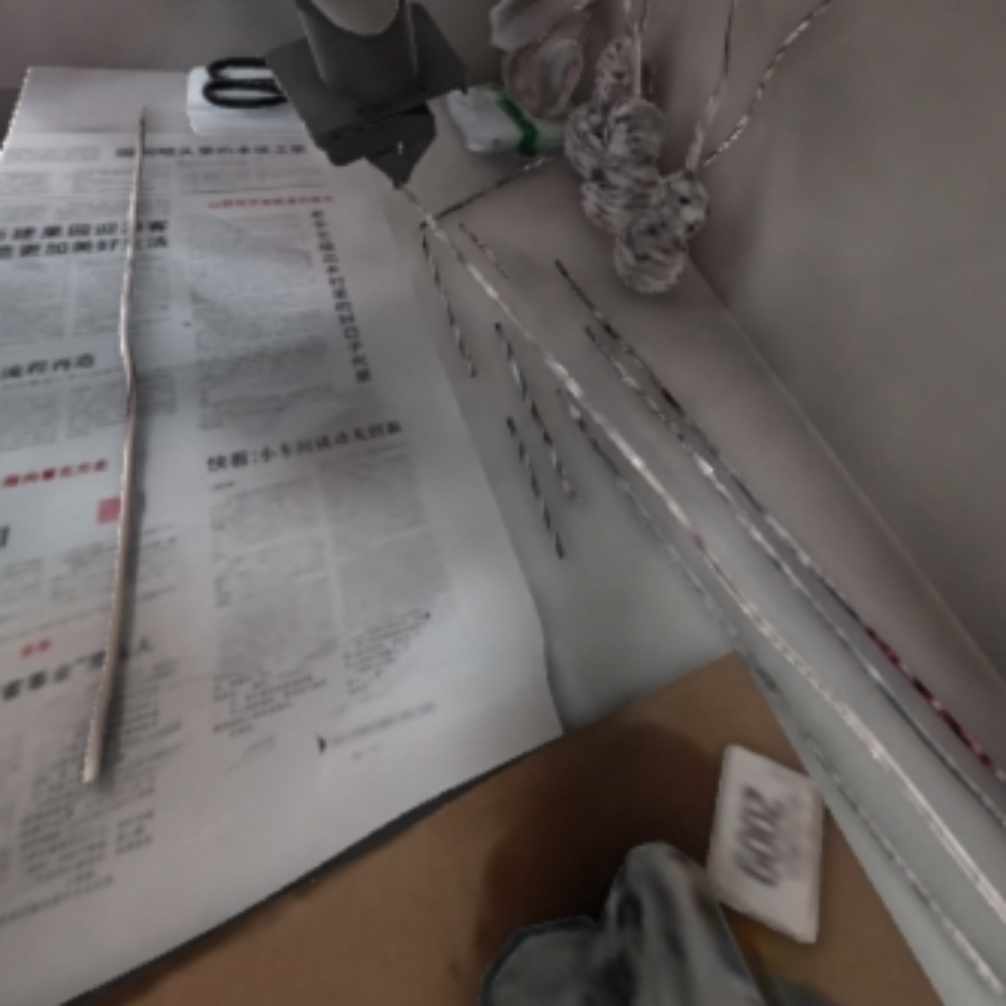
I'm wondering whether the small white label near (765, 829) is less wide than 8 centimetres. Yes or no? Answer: yes
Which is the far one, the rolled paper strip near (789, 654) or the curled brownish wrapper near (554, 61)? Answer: the curled brownish wrapper
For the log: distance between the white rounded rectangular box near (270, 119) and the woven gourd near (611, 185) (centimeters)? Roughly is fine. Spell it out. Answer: thirty-one centimetres
